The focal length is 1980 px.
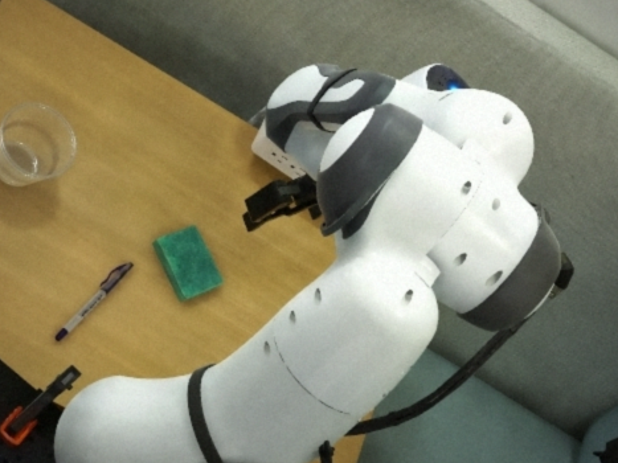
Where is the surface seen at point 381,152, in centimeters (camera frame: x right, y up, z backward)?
(5.7, 6.2, -155.7)

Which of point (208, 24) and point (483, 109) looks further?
point (208, 24)

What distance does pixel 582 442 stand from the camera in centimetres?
301.5

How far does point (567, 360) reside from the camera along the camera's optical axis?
2.96 metres

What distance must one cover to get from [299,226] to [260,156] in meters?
0.11

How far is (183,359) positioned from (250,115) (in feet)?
1.46

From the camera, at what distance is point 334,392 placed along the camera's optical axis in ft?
5.11

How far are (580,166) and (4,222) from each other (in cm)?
76.4

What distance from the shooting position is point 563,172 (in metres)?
2.61

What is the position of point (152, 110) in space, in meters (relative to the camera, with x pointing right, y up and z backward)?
(-0.197, 0.153, -2.495)

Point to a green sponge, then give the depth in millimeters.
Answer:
[193, 270], 2423 millimeters

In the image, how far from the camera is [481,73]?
250.2 cm

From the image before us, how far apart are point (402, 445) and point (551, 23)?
74.2 centimetres

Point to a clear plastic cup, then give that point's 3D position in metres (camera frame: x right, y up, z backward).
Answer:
(11, 172), at (-0.347, 0.069, -2.307)

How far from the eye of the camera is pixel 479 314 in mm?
1598

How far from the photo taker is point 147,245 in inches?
95.35

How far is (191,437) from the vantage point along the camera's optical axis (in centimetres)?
161.6

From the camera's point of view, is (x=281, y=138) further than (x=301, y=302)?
Yes

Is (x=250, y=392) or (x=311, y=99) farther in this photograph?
(x=311, y=99)

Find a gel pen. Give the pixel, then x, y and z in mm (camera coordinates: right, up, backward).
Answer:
(98,294), at (-250, -75, -2353)
